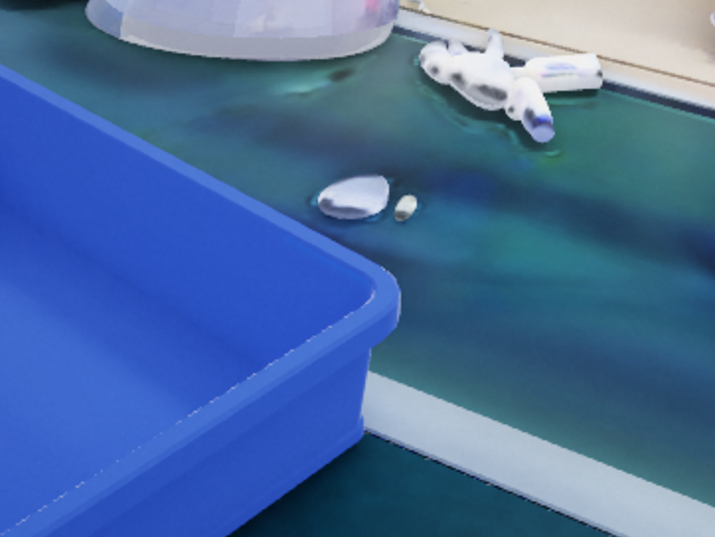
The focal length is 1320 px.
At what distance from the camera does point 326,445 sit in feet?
2.228

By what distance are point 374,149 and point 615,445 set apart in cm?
34.5

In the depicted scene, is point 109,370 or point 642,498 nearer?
point 642,498

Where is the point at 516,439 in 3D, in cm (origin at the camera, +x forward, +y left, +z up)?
(70.2, -8.5, -9.1)

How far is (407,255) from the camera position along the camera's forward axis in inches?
33.82

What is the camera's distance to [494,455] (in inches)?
27.25

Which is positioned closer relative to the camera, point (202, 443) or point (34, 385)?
point (202, 443)

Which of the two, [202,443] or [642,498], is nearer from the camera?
[202,443]

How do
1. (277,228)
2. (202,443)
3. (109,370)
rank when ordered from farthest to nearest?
(109,370)
(277,228)
(202,443)

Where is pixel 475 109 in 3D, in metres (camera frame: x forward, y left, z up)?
(1.025, -0.091, 0.123)

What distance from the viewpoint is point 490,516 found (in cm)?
65.7

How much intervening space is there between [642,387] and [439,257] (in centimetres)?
17.1

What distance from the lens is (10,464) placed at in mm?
680

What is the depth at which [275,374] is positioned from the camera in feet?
1.954

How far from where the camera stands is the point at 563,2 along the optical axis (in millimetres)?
1167

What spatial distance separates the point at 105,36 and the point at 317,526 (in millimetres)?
610

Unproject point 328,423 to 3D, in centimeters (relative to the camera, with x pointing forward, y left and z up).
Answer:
(66.9, 1.4, -7.8)

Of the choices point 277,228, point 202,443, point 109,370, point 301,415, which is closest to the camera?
point 202,443

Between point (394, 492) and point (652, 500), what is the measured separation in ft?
0.430

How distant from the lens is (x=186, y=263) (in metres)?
0.763

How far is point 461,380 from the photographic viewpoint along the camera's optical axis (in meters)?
0.755

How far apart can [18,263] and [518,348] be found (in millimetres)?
314

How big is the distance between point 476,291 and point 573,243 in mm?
87
